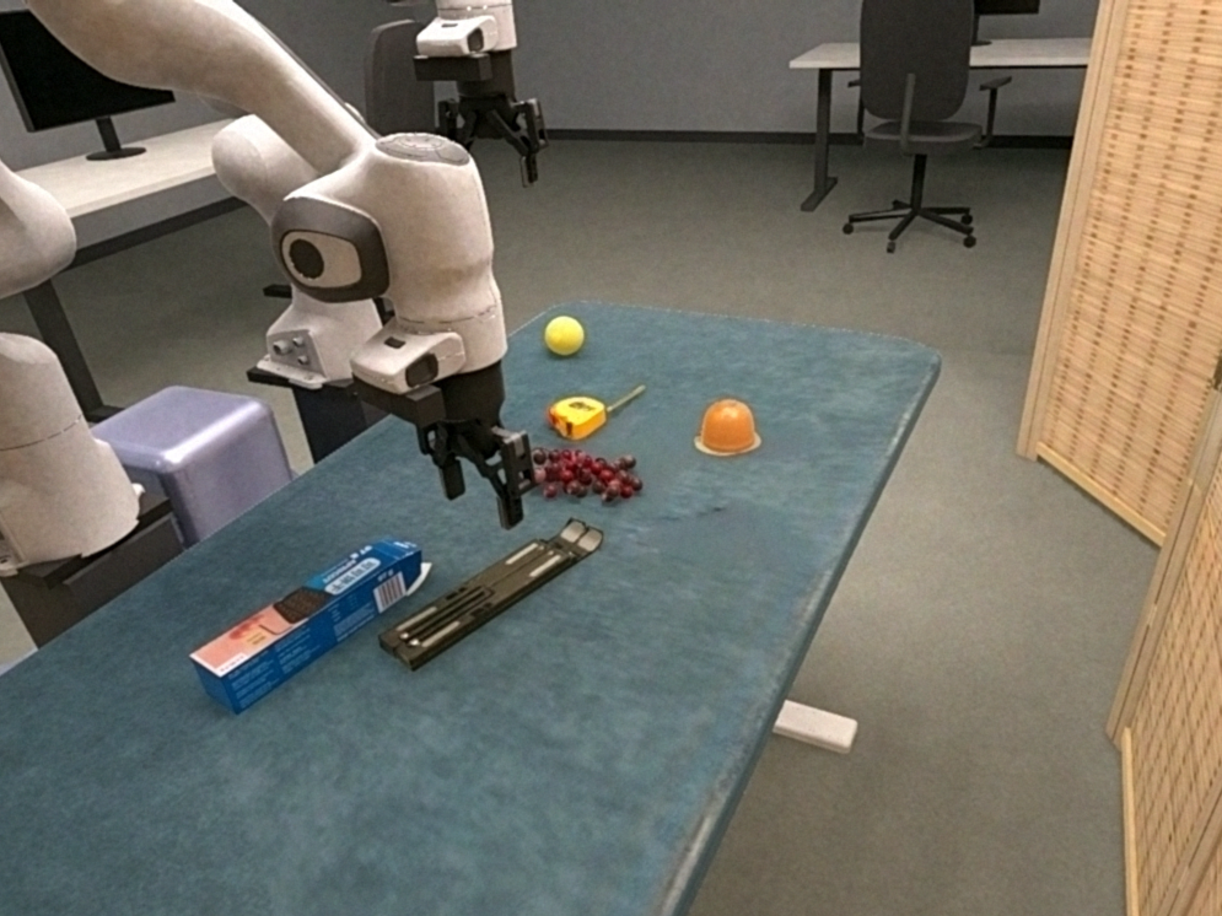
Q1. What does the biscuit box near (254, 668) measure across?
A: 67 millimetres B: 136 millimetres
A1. A

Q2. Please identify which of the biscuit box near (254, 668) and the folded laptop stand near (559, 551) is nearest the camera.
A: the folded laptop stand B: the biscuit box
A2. B

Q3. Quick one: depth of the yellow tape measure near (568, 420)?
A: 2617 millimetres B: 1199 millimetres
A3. B

